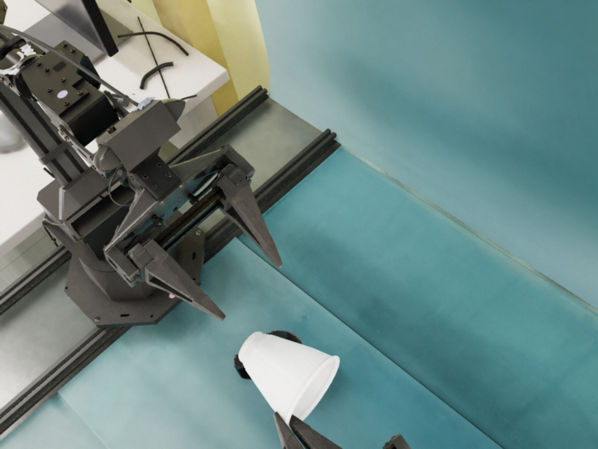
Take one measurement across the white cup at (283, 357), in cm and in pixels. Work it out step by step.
Real span ≈ 8.9 cm
Edges: (261, 332), (320, 399)
Span in pixels = √((320 − 261)² + (399 − 332)²) = 89 px
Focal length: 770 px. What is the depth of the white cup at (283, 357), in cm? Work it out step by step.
Depth = focal length × real span ÷ span in pixels = 770 × 8.9 ÷ 89 = 77.0 cm
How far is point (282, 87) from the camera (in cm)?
130.2
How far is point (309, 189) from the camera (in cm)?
121.6
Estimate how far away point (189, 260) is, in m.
1.115
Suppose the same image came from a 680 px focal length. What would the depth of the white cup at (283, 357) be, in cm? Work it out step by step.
Depth = focal length × real span ÷ span in pixels = 680 × 8.9 ÷ 89 = 68.0 cm
